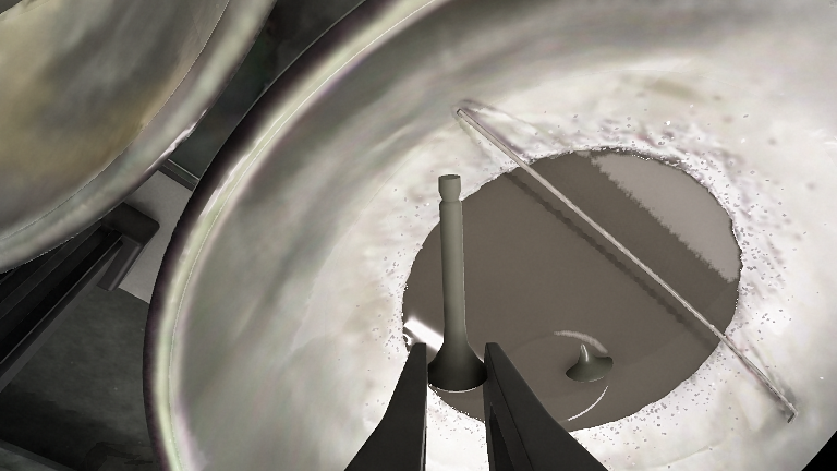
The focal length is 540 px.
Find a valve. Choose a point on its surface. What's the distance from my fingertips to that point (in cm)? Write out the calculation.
Where the fingertips would meet: at (454, 359), depth ≈ 13.7 cm
Valve: at (455, 364), depth ≈ 12.6 cm
Forward = object depth - fingertip depth = 12.6 - 13.7 = -1.1 cm
Right of the fingertips ≈ -0.1 cm
Down from the fingertips ≈ -0.1 cm
Total distance = √(forward² + right² + down²) = √((-1.1)² + (-0.1)² + (-0.1)²) = 1.1 cm
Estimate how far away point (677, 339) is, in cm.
25.8
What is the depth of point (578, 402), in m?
0.273
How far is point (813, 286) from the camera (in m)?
0.231
